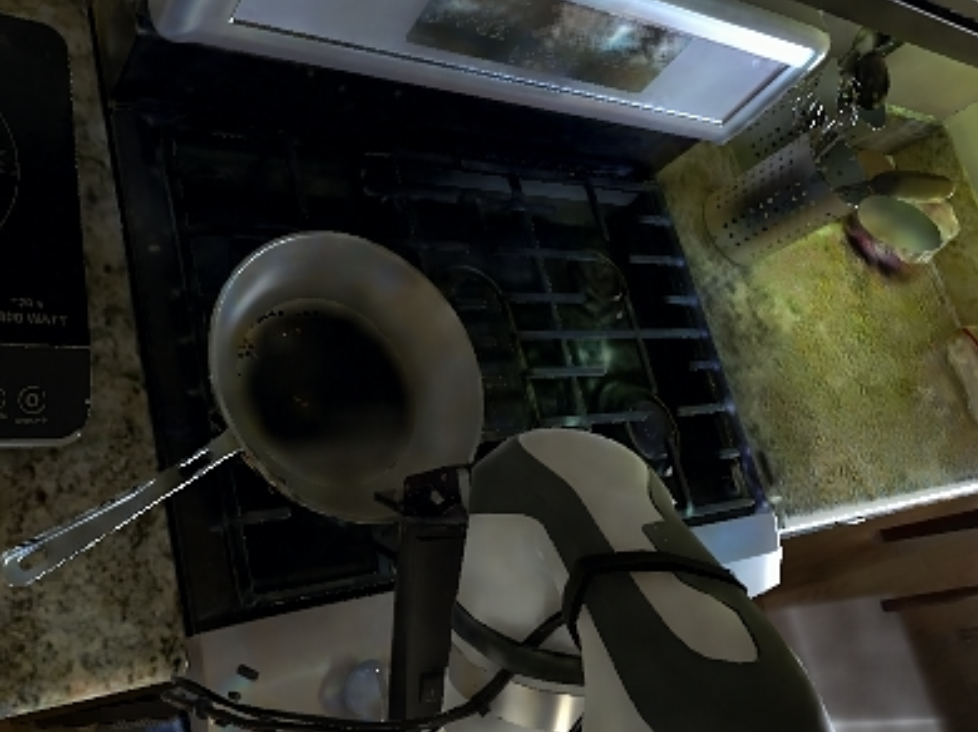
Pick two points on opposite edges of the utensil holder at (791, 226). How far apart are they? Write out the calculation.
True span ≈ 11.7 cm
Opposite edges: (760, 163), (807, 235)
Span in pixels = √((807 - 760)² + (235 - 163)²) = 86 px
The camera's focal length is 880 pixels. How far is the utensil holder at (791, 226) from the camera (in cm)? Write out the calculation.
Distance = focal length · true span / span in pixels = 880 · 11.7 / 86 = 119.7 cm
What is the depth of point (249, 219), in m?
0.88
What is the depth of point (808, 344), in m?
1.32
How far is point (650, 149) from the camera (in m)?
1.16
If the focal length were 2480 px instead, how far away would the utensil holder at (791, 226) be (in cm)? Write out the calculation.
Distance = focal length · true span / span in pixels = 2480 · 11.7 / 86 = 337.4 cm
